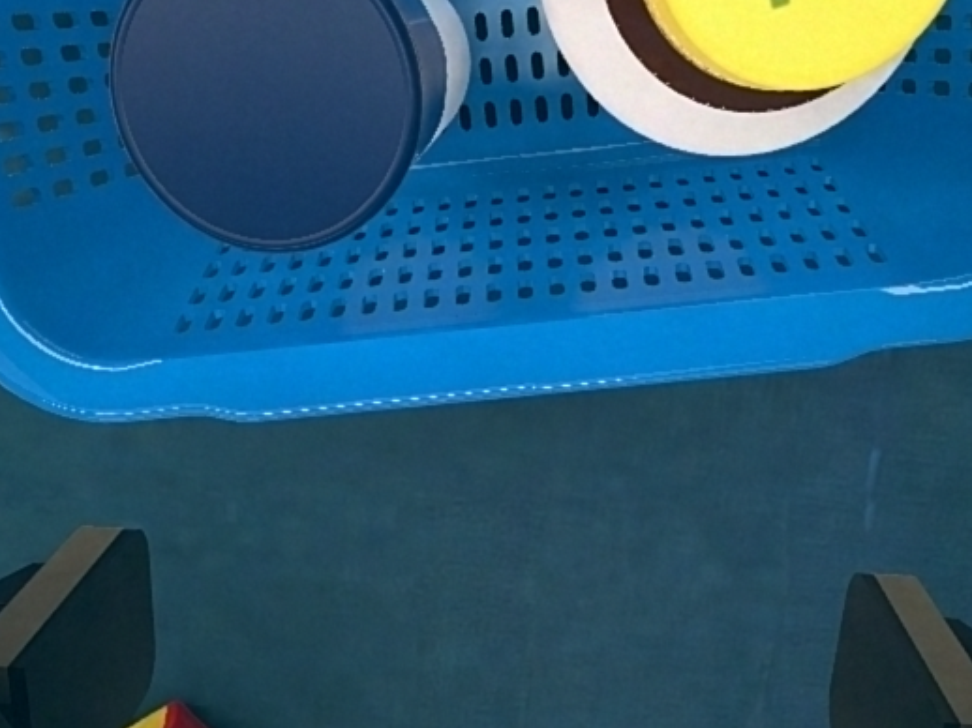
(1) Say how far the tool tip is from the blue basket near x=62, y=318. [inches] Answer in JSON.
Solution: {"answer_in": 7.2}
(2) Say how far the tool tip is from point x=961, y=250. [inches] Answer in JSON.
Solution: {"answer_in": 7.1}
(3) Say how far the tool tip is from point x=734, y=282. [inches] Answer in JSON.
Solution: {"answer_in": 6.1}
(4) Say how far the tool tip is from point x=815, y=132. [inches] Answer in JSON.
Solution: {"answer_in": 4.1}
